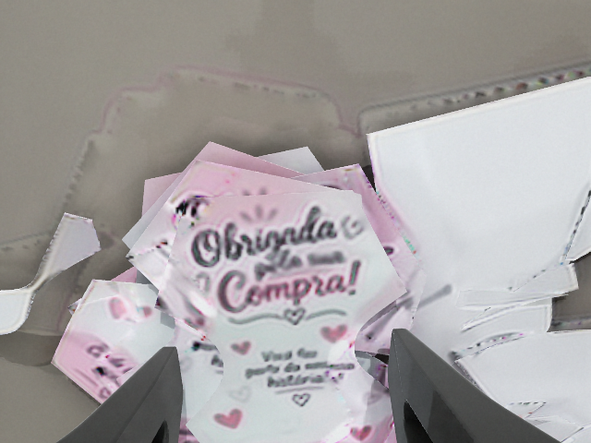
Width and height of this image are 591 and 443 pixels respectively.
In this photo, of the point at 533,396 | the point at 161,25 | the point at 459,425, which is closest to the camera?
the point at 459,425

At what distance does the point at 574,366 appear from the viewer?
0.433ft

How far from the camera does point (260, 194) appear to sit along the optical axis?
9.7 cm

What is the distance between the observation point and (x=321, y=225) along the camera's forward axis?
0.100 metres

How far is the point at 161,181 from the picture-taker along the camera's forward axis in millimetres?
102

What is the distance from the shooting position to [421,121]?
99 millimetres

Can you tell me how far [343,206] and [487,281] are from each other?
0.044m

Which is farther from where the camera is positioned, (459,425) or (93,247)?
(93,247)

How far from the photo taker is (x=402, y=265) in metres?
0.110

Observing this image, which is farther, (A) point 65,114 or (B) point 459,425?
(A) point 65,114

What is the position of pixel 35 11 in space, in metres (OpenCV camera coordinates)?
(-0.046, -0.037, 0.094)

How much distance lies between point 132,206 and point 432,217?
63 mm

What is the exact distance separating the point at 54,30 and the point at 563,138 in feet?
0.324

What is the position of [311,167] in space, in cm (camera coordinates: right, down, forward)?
(0.3, -1.0, 10.2)

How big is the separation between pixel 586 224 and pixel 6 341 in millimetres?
137

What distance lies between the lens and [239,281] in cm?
10.6

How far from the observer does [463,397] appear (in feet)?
0.255
